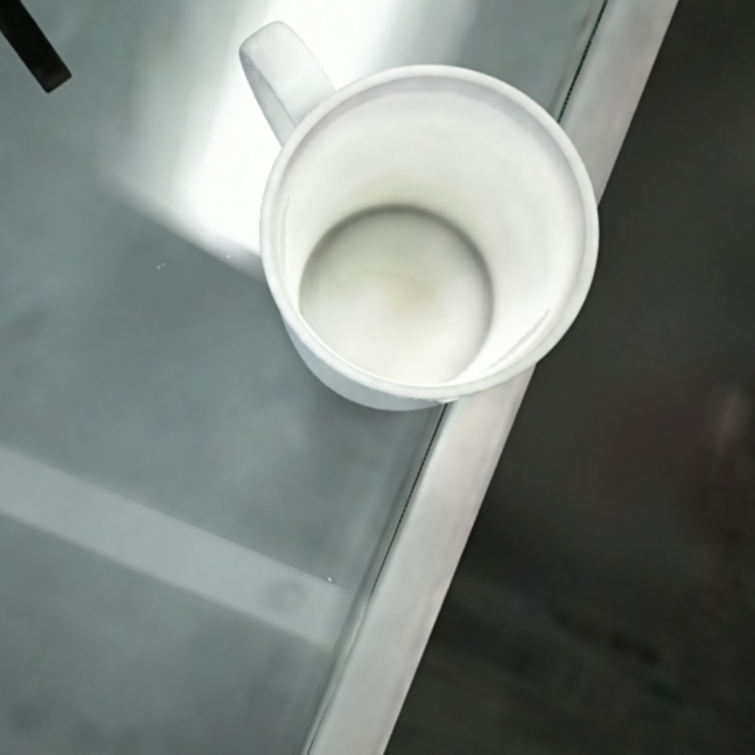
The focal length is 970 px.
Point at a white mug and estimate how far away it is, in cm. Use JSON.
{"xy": [444, 250], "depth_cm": 36.9}
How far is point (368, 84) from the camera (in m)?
0.260
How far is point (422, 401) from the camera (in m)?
0.280
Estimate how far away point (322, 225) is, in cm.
35.7
